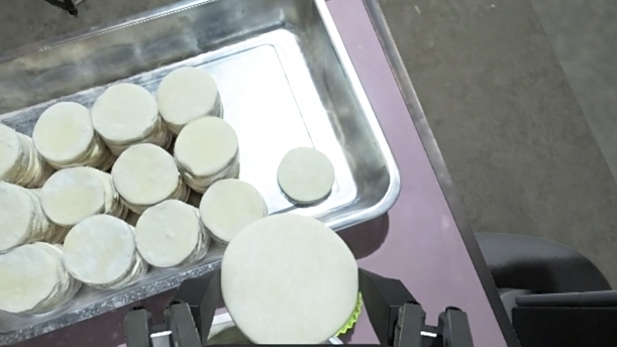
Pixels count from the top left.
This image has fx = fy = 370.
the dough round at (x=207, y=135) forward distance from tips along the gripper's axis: 22.7 centimeters.
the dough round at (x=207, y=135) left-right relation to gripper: Left.
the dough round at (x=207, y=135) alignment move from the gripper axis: Left: 8.4 centimeters, up: 7.0 centimeters.
